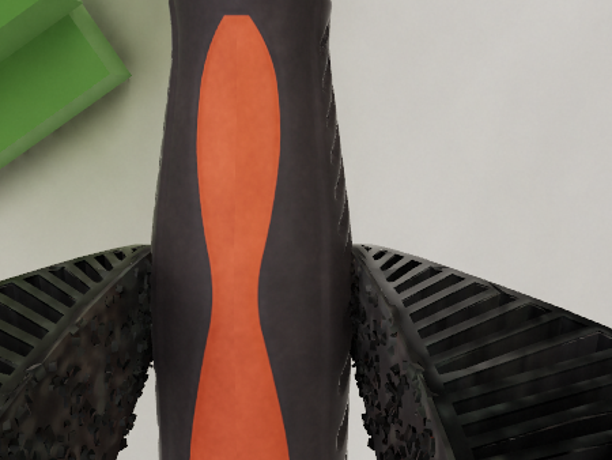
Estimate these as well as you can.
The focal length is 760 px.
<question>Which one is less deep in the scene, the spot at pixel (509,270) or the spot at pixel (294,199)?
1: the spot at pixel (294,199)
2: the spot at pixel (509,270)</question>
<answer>1: the spot at pixel (294,199)</answer>
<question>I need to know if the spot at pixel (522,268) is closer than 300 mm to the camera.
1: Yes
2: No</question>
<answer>1: Yes</answer>
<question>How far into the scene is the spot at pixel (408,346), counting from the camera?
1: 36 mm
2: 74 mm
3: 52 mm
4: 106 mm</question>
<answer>2: 74 mm</answer>
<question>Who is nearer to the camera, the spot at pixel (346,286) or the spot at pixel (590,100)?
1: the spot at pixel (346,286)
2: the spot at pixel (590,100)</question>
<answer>1: the spot at pixel (346,286)</answer>
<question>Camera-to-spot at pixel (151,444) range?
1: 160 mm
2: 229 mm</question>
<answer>2: 229 mm</answer>
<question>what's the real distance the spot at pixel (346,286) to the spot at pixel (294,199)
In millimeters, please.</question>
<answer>14 mm</answer>
